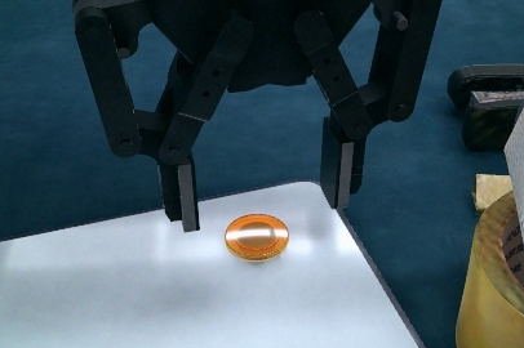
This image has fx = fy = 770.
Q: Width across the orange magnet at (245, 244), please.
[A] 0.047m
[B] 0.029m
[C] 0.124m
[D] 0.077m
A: B
